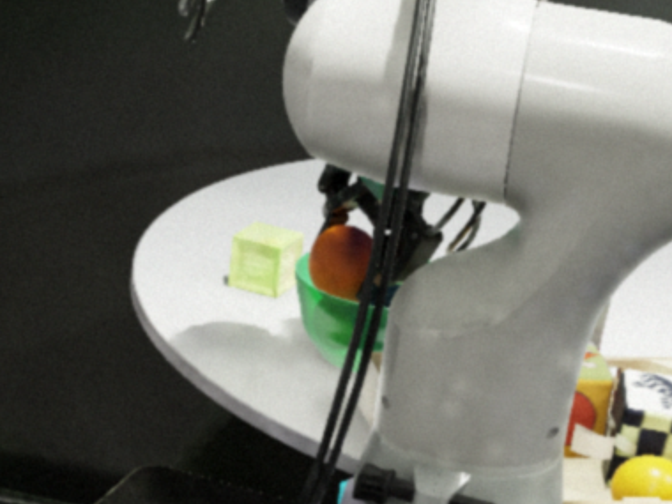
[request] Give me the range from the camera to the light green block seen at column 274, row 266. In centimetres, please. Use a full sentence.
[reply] The estimated depth of the light green block seen at column 274, row 266 from the camera is 186 cm.
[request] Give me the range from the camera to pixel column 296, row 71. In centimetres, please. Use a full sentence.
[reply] The estimated depth of pixel column 296, row 71 from the camera is 99 cm.
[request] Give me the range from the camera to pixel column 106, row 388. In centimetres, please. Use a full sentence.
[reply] The estimated depth of pixel column 106, row 388 from the camera is 276 cm.
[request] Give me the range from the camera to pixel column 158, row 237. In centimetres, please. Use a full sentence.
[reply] The estimated depth of pixel column 158, row 237 from the camera is 199 cm.
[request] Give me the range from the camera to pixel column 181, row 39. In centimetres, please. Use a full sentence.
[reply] The estimated depth of pixel column 181, row 39 from the camera is 256 cm.
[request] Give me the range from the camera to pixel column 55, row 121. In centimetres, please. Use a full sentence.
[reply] The estimated depth of pixel column 55, row 121 from the camera is 264 cm.
